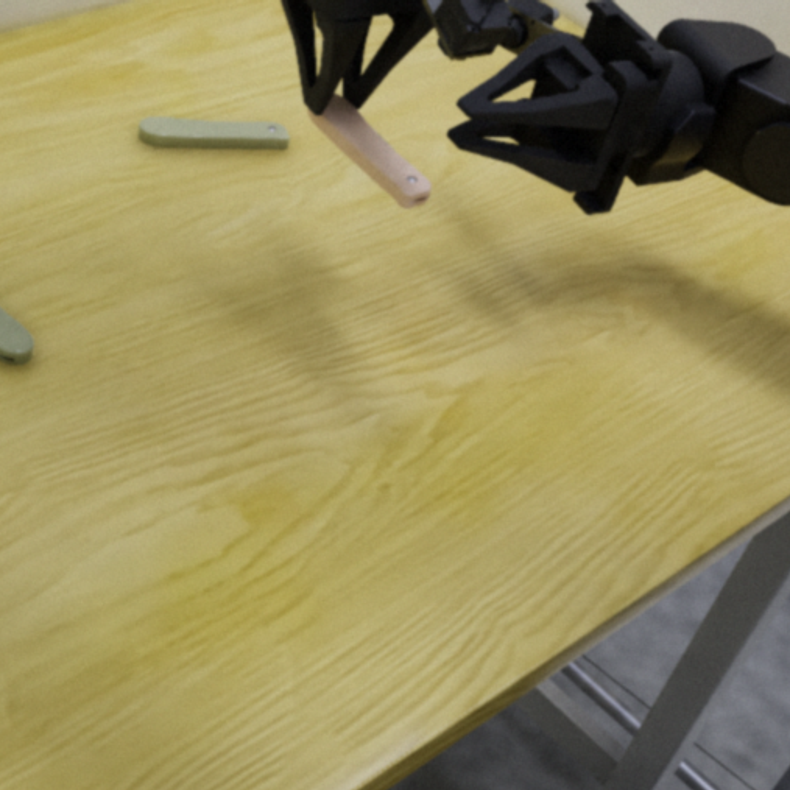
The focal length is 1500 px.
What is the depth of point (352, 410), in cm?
83.2
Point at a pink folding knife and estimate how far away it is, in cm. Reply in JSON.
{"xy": [402, 175], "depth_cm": 78.4}
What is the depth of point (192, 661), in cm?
69.2
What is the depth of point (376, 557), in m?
0.757
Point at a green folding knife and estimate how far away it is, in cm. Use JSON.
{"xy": [231, 137], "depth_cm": 98.7}
